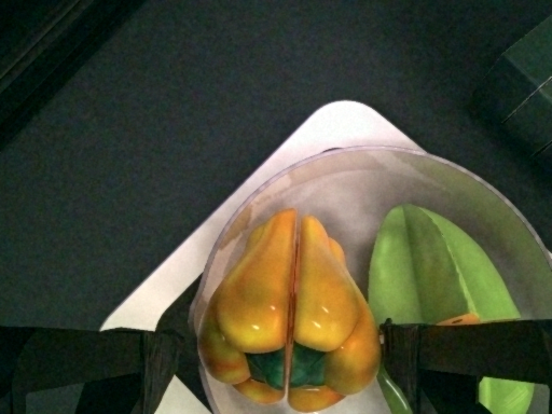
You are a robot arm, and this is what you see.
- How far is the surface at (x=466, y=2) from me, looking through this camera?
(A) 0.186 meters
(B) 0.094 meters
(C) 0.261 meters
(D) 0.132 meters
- (C) 0.261 meters
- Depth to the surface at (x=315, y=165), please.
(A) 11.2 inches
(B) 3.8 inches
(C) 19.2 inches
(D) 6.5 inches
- (D) 6.5 inches
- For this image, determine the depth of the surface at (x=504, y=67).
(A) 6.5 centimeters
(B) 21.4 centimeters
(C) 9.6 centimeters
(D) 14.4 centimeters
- (B) 21.4 centimeters
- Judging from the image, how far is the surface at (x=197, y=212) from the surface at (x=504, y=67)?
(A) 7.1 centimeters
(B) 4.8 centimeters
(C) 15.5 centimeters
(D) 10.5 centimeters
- (C) 15.5 centimeters
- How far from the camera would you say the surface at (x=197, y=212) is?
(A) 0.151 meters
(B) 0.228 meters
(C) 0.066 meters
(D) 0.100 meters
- (B) 0.228 meters
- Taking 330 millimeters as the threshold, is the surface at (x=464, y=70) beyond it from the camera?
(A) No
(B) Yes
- (A) No
